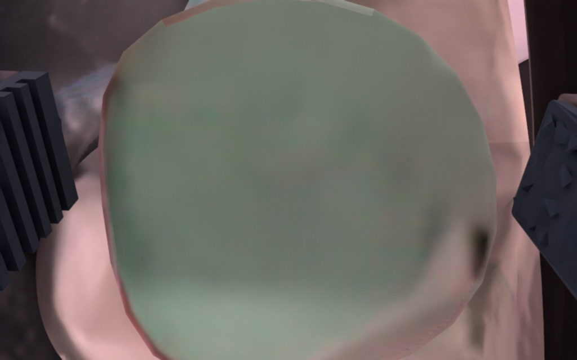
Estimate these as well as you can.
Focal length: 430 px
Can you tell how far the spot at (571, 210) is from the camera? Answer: about 0.063m
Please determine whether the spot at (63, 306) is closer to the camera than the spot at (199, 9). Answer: no
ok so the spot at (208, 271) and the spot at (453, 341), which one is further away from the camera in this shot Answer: the spot at (453, 341)
